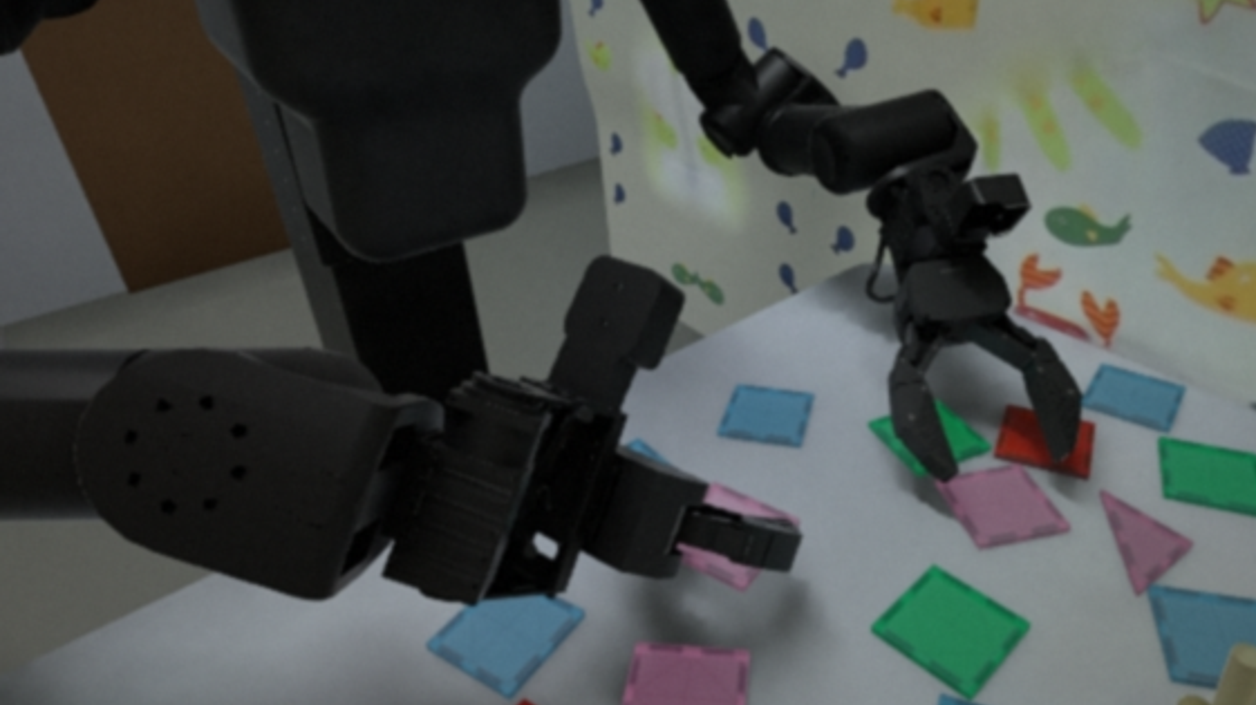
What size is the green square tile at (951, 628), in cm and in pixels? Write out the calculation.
Physical span ~ 7.6 cm
Opposite edges: (902, 593), (1002, 664)
Apparent span = sqrt((1002 - 902)**2 + (664 - 593)**2) = 123 px
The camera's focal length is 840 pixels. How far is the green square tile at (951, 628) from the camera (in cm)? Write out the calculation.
Depth = focal length * physical span / apparent span = 840 * 7.6 / 123 = 51.9 cm
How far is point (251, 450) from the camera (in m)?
0.299
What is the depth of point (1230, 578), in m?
0.584
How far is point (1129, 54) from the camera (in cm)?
71.1
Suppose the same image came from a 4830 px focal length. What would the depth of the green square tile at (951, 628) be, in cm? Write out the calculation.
Depth = focal length * physical span / apparent span = 4830 * 7.6 / 123 = 298.4 cm
